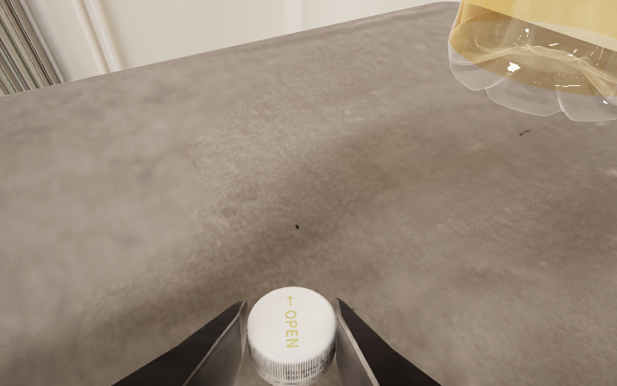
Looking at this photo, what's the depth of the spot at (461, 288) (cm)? 21.9
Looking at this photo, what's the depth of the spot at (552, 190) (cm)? 28.2
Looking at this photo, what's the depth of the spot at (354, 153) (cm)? 31.7
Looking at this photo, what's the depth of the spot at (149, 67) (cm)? 44.3
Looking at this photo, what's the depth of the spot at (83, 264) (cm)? 23.2
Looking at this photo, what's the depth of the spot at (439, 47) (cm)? 48.6
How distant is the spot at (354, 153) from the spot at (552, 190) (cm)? 15.8
